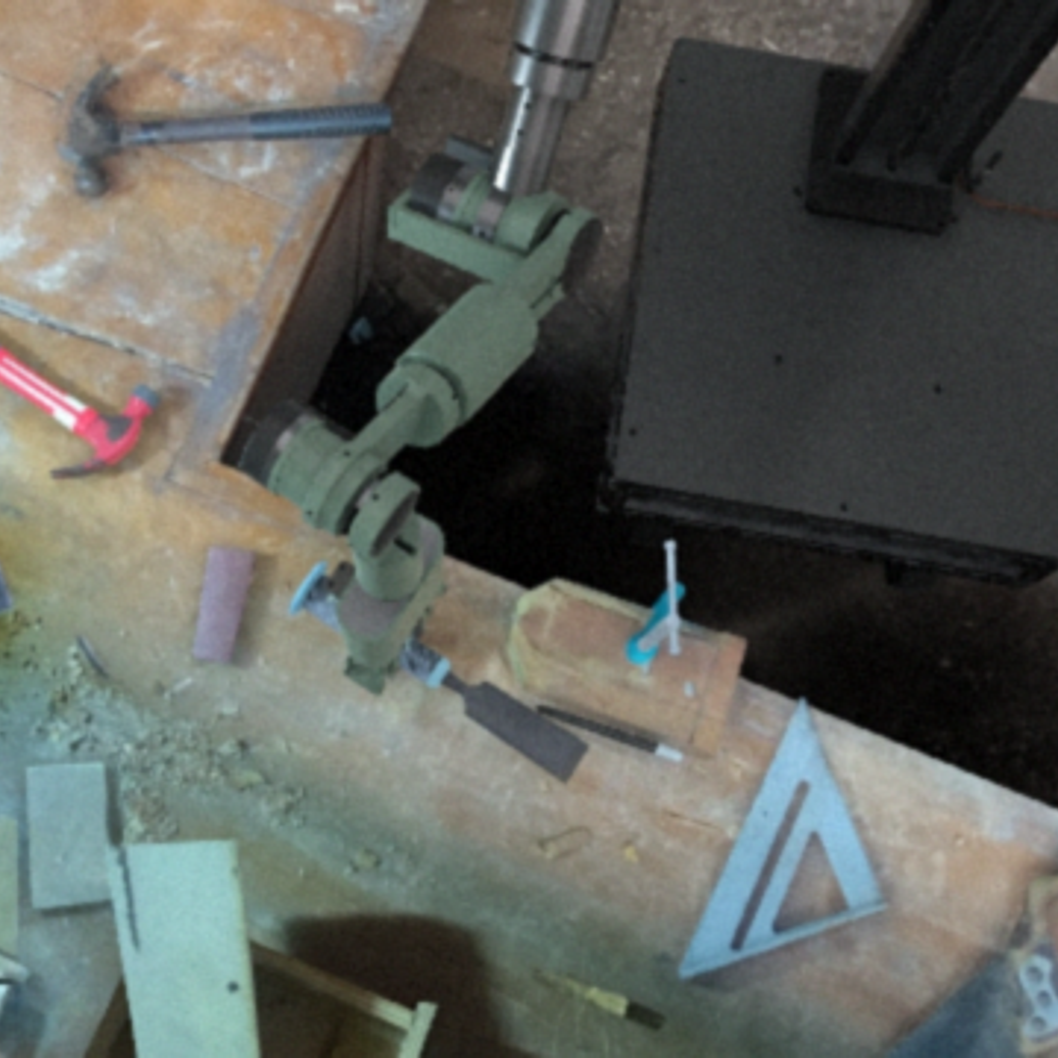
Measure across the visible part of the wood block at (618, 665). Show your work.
True size ≈ 19.4 cm
Endpoints: (508, 630), (731, 701)
Apparent size = √((731 − 508)² + (701 − 630)²) = 234 px
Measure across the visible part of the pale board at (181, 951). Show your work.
True size ≈ 9.6 cm
Endpoints: (121, 958), (249, 945)
Apparent size = √((249 − 121)² + (958 − 945)²) = 129 px
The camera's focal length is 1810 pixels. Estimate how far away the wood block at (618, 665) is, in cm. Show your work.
Depth = focal length × true size ÷ apparent size = 1810 × 19.4 ÷ 234 = 150.1 cm
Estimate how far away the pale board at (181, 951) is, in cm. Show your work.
Depth = focal length × true size ÷ apparent size = 1810 × 9.6 ÷ 129 = 134.7 cm
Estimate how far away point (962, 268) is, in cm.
213.7
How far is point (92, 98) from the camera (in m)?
1.66
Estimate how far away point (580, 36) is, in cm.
125.2
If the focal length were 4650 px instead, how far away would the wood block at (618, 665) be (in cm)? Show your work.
Depth = focal length × true size ÷ apparent size = 4650 × 19.4 ÷ 234 = 385.5 cm
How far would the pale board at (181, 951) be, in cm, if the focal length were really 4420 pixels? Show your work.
Depth = focal length × true size ÷ apparent size = 4420 × 9.6 ÷ 129 = 328.9 cm
